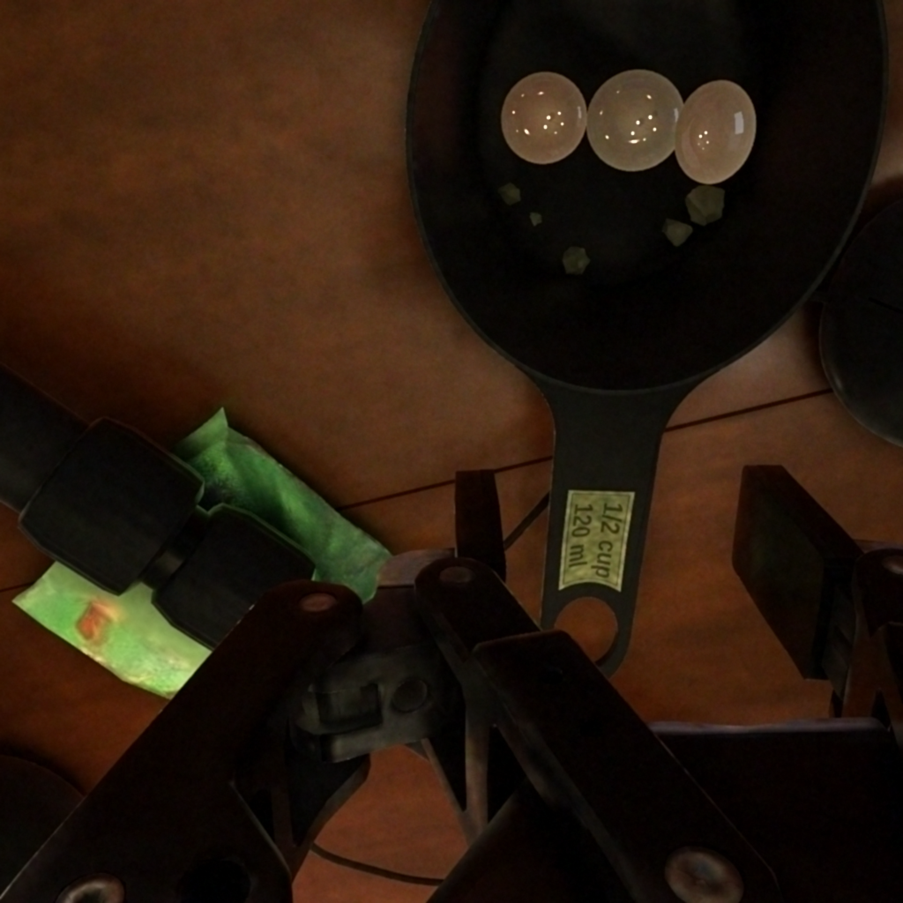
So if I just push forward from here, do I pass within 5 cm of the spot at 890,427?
no

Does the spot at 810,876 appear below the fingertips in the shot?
yes

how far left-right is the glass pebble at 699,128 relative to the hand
right 1.8 cm

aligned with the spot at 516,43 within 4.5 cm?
no

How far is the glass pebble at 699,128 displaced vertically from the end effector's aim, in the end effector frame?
up 6.8 cm

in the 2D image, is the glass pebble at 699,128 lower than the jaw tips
no

